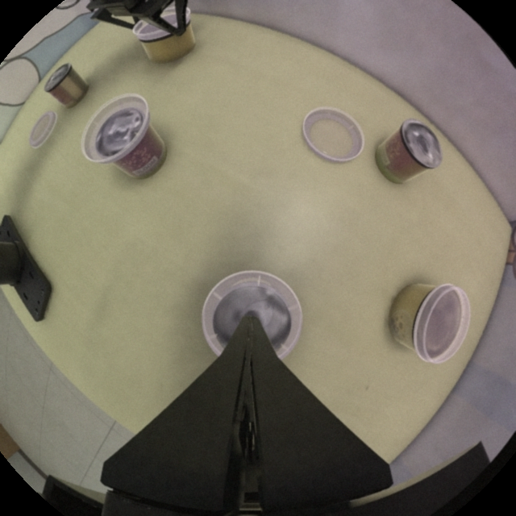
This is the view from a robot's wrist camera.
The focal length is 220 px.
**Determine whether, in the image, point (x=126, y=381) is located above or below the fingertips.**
Below.

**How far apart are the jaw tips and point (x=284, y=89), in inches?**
10.8 in.

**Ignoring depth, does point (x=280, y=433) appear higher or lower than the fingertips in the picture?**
Lower.

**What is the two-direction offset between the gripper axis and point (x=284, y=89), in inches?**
1.7 in to the right, 6.2 in up.

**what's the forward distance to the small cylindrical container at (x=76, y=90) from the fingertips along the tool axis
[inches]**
9.0 in.

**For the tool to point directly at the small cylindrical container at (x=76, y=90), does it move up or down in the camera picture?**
Up.

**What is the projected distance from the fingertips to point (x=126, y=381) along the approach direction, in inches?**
2.0 in.

